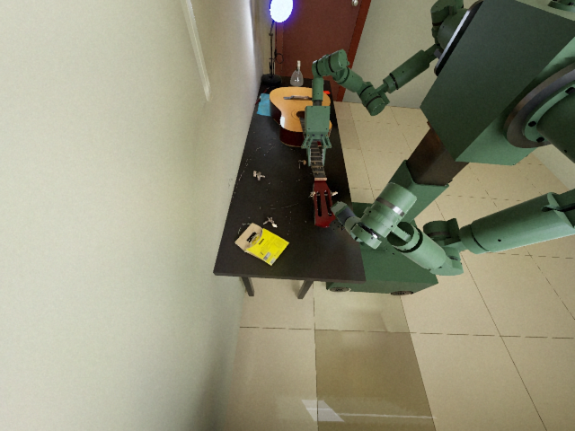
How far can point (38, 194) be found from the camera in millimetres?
174

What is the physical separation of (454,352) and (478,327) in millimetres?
268

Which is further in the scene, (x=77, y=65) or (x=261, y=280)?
(x=261, y=280)

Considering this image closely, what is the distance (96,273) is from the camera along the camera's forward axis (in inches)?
9.22

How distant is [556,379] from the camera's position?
1.160 m

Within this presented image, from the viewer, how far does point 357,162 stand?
212.4 cm

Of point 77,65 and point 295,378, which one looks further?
point 295,378

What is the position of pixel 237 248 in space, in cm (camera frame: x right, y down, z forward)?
(-17.4, 11.4, 69.4)

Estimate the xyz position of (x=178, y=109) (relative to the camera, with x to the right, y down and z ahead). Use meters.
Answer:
(-0.211, -0.206, 0.385)

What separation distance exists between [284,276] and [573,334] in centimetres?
207.9

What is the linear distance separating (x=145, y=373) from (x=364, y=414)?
1.197 meters

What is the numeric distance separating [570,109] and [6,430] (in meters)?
0.854

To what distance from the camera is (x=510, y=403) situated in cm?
108.4

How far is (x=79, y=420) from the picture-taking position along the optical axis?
0.225 m

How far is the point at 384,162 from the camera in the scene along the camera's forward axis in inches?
84.86

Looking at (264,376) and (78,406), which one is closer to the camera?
(78,406)

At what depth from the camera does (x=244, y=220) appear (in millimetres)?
759
